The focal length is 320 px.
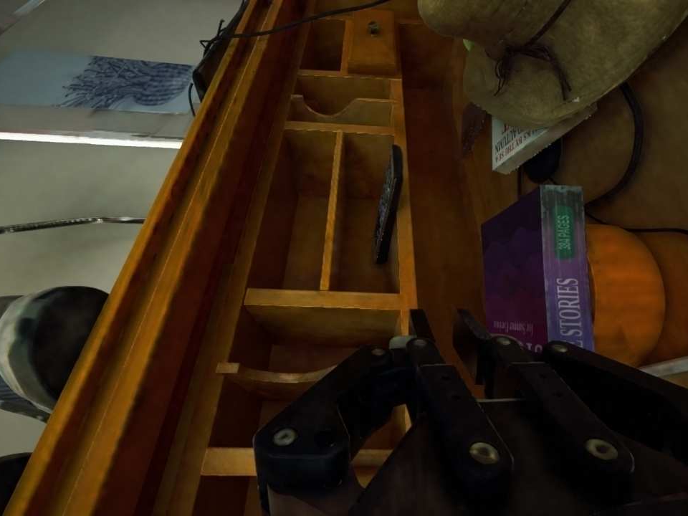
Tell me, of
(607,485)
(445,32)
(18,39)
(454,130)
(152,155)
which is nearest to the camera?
(607,485)

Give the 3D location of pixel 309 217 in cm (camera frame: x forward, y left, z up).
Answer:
(56.0, 5.3, 6.9)

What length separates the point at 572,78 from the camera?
247 mm

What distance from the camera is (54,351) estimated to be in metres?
0.253

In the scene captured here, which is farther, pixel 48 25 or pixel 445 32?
pixel 48 25

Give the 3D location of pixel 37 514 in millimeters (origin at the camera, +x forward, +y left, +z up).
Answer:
(222, 191, -162)

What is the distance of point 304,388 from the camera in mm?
334

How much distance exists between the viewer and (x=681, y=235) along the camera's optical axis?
18.4cm

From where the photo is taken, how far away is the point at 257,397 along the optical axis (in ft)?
1.260

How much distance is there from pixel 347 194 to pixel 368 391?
479mm

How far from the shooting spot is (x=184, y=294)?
28.4cm

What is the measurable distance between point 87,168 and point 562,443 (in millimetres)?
950

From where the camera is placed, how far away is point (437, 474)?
6.9cm

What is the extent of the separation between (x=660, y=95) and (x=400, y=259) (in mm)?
241

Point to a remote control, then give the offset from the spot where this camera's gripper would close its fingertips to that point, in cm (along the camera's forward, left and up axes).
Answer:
(383,223), offset (23.8, -0.2, 7.9)

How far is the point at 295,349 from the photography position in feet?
1.442

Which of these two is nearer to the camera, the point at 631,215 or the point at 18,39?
the point at 631,215

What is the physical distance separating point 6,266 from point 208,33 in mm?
879

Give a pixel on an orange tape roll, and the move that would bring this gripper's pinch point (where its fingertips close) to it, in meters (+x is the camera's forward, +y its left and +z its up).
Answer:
[620, 285], offset (0.029, -0.132, 0.018)
